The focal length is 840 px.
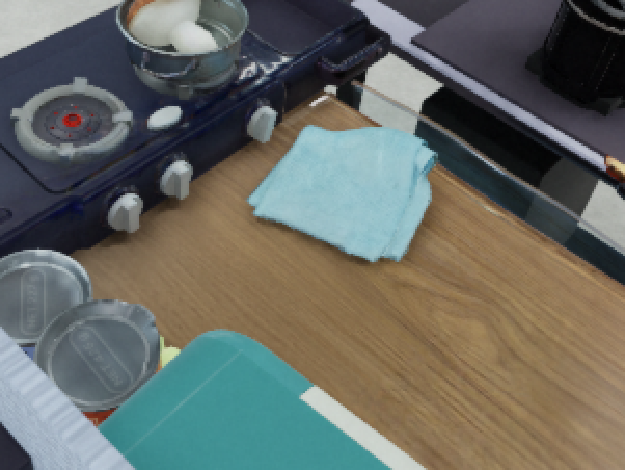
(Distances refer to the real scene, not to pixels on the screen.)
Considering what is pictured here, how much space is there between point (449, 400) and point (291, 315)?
0.117m

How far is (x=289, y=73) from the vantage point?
0.684 meters

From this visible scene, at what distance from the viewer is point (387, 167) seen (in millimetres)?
654

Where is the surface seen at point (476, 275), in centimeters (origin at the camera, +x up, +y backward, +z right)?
(-2.9, -61.9, 11.9)

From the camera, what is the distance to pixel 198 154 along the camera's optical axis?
63.1cm

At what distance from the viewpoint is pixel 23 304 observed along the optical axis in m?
0.501

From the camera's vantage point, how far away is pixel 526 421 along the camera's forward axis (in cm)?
54.6

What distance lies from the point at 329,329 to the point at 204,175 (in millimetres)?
165

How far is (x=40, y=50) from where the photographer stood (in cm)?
66.1

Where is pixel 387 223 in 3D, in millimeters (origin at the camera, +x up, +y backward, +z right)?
(9, -632, 56)

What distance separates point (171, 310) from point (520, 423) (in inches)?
9.29

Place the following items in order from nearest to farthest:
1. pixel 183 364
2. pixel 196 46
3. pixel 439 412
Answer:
1. pixel 183 364
2. pixel 439 412
3. pixel 196 46

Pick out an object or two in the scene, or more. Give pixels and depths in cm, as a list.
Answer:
- blue cloth (387,179): 65.0 cm

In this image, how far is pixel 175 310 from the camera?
1.869ft

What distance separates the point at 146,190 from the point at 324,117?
0.182 meters

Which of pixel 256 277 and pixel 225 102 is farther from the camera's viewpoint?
pixel 225 102

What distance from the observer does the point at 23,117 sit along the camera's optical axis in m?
0.593

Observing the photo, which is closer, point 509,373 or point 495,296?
point 509,373
